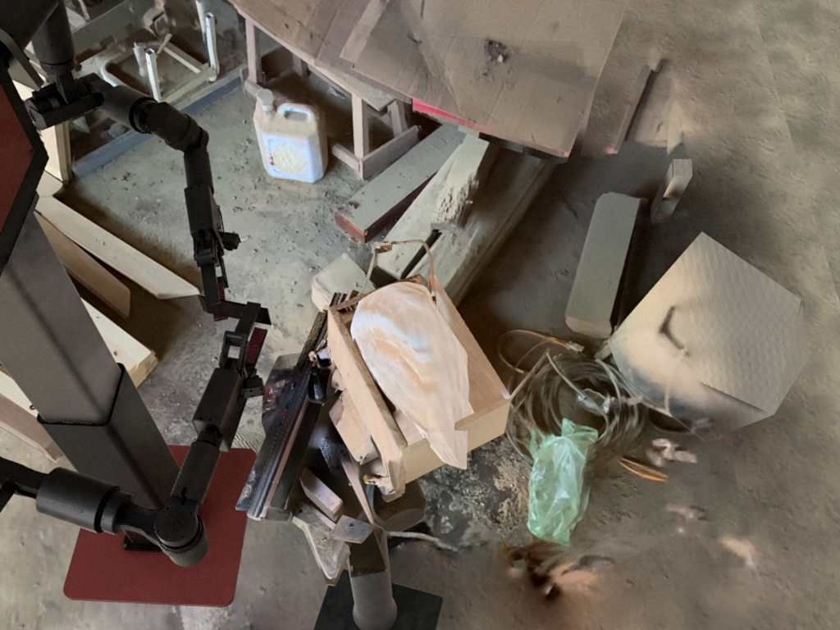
What is the width of the white plastic jug, in meters? Answer: 0.21 meters
Please work out how wide the grey block is. Report lengths in meters. Answer: 0.16 meters
What's the biggest dimension of the green plastic bag, in meters? Answer: 0.30 meters
which one is more distant the white plastic jug or the green plastic bag Answer: The white plastic jug
Judging from the image, how far is the light wood board at column 157, row 286 from the white plastic jug at column 297, row 162, in meters? Answer: 0.69 meters
